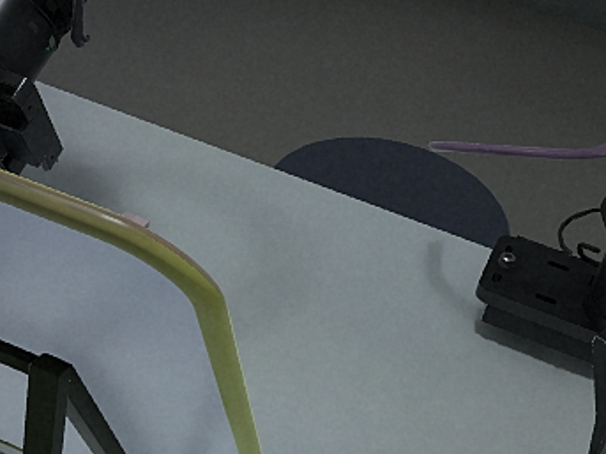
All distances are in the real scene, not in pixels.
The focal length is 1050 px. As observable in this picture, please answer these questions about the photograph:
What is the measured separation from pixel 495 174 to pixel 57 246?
2082 mm

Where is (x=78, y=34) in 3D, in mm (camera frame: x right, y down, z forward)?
(-115, -99, 540)

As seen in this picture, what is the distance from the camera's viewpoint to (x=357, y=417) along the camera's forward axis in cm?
64.2

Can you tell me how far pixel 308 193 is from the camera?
823 millimetres

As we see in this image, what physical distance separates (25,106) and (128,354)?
21.7 centimetres

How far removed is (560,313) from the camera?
681mm

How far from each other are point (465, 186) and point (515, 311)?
705mm

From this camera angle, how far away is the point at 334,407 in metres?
0.646

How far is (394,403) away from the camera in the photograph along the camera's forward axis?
2.154ft

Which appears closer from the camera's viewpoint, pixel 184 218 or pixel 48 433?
pixel 48 433

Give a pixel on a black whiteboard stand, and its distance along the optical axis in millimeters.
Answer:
(66,398), 339 millimeters

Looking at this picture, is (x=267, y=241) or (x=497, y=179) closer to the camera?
(x=267, y=241)

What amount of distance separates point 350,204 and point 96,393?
47.1 centimetres

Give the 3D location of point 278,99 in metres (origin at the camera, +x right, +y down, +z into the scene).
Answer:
(-0.056, -0.287, 2.382)

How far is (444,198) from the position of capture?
1350mm

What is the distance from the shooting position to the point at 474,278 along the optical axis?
77.0cm

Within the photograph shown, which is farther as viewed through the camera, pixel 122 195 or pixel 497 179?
pixel 497 179

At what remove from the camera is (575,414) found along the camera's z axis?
674 mm
